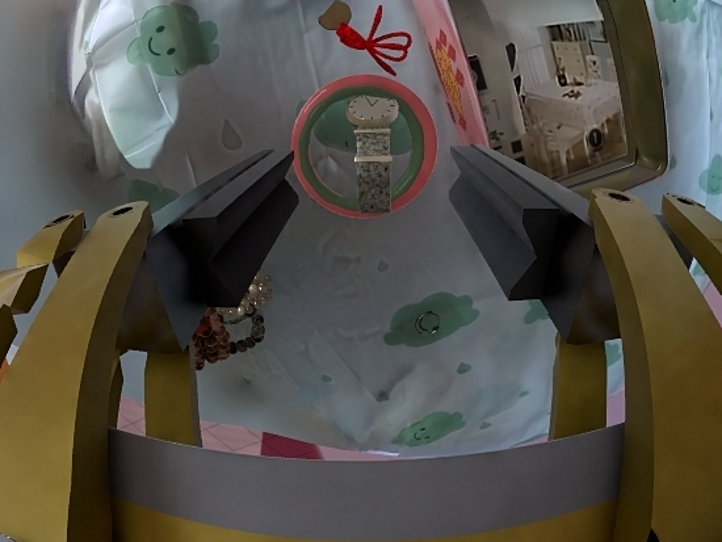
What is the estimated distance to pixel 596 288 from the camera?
48 mm

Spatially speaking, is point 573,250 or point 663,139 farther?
point 663,139

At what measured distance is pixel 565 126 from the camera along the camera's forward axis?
20.0cm

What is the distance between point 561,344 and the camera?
0.056 meters

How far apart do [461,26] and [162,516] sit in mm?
234

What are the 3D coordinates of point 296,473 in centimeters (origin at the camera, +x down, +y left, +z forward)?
(1.2, 0.4, 1.8)

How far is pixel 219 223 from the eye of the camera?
0.062 meters

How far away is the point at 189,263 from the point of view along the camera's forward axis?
0.208 feet

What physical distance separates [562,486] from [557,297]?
5.1 centimetres

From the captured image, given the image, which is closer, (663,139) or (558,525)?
(558,525)

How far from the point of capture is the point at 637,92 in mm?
171

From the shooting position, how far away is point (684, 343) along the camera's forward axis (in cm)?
1.7

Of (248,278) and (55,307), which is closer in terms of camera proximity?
(55,307)

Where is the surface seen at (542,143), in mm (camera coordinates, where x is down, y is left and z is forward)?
(-86, -123, 205)

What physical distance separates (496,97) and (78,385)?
9.15 inches

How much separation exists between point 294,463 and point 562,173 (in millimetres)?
259

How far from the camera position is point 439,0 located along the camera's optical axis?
133 mm
